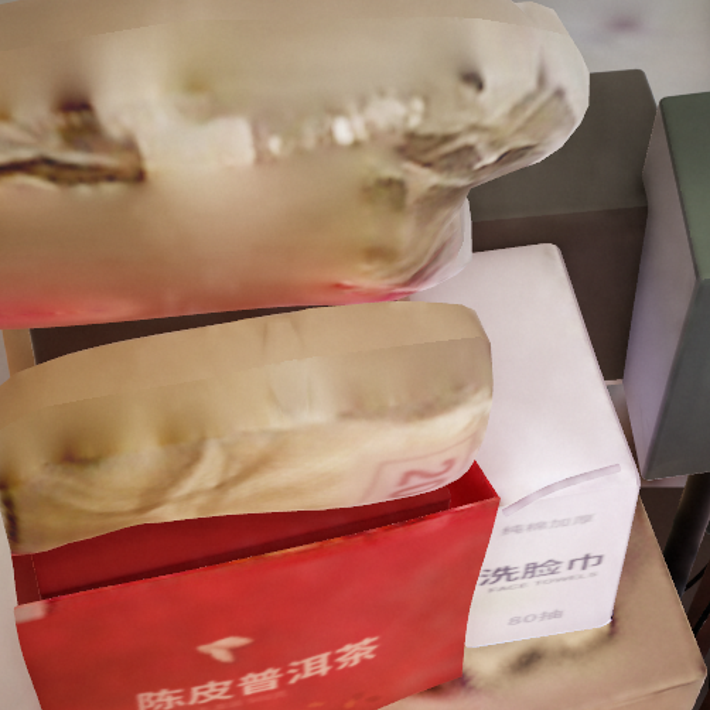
**Question:** I want to know how far the surface at (555, 249) is from the camera. In centimetres, please. Return JSON.
**Answer:** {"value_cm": 104.5}

**Question:** Estimate the distance between the camera and the surface at (337, 596). In centimetres, please. Return JSON.
**Answer:** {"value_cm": 91.6}

**Question:** Please compute the straight-line distance between the beige parcel located at (85, 426) and the red tea package located at (125, 641). In centimetres, please. Return JSON.
**Answer:** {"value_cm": 14.2}

